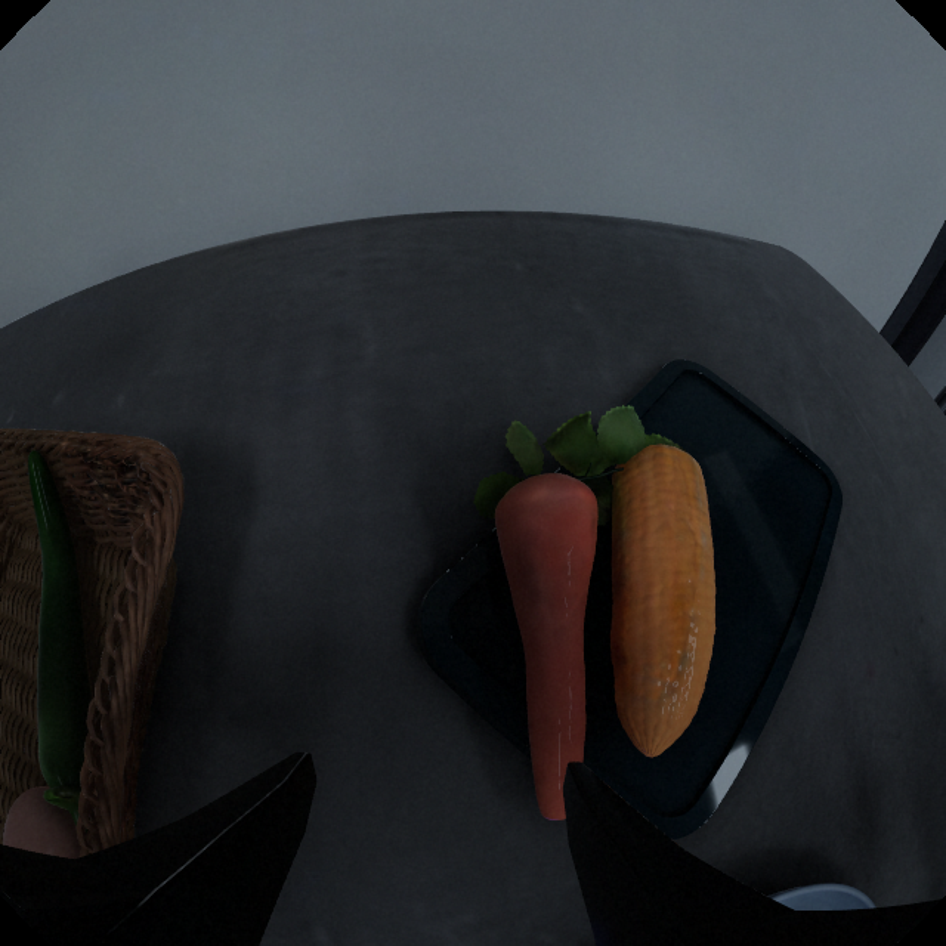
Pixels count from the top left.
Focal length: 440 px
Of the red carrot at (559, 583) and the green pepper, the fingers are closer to the red carrot.
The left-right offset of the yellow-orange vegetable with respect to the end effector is 7.5 centimetres to the right.
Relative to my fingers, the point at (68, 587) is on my left.
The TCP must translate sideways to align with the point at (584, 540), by 5.0 centimetres to the right.
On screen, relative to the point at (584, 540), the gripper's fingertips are lower.
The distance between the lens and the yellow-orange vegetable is 14.4 centimetres.
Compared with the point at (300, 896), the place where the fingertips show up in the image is higher.
